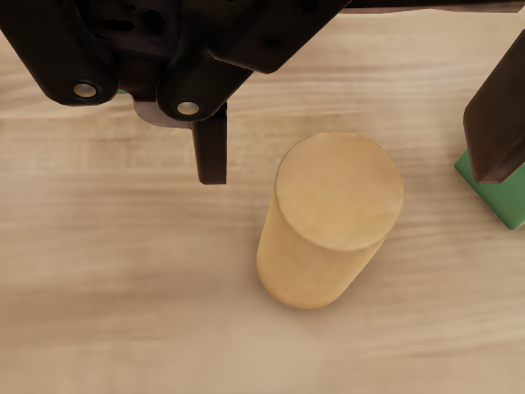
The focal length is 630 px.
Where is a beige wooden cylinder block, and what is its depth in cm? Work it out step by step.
Location: (346, 190)
Opposite edges: (268, 207), (387, 235)
Apparent span = √((387 − 268)² + (235 − 207)²) = 122 px
True span ≈ 3.7 cm
Distance from the camera = focal length × true span / apparent span = 630 × 3.7 / 122 = 19.1 cm
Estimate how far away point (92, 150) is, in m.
0.273
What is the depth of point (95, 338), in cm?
24.2
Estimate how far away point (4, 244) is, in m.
0.256
